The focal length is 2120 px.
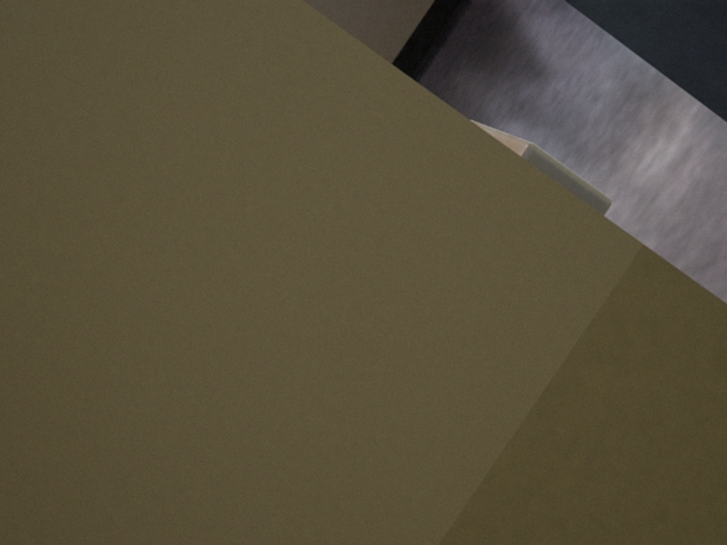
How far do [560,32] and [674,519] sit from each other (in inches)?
80.03

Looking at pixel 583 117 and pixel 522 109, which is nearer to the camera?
pixel 583 117

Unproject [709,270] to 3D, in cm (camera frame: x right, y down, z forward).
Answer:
(27.5, -0.1, 168.0)

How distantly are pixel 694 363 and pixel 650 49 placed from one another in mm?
504

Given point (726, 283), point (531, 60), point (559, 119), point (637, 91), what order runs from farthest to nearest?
1. point (531, 60)
2. point (559, 119)
3. point (637, 91)
4. point (726, 283)

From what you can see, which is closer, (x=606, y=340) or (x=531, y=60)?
(x=606, y=340)

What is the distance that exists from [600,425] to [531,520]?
16mm

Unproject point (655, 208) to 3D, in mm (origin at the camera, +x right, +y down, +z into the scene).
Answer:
(253, -55, 1834)

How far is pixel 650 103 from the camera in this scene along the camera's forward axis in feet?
6.478

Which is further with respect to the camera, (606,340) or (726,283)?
(726,283)

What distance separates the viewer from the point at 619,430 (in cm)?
28.9

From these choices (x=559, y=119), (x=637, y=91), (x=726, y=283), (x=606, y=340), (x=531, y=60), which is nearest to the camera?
(x=606, y=340)

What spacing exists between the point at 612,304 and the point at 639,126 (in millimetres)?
1700

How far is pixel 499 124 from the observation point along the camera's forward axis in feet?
7.542

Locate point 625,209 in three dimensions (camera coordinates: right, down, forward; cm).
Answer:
(23.4, -5.6, 188.6)

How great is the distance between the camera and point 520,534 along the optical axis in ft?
0.945

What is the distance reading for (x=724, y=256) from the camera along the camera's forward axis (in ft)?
5.489

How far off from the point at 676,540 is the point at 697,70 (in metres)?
0.505

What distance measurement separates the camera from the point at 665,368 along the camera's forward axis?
289 mm

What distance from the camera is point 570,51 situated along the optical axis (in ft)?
7.340

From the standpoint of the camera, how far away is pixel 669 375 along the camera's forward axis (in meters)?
0.289

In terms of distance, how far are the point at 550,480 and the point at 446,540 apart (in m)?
0.016

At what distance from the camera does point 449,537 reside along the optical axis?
0.937 ft
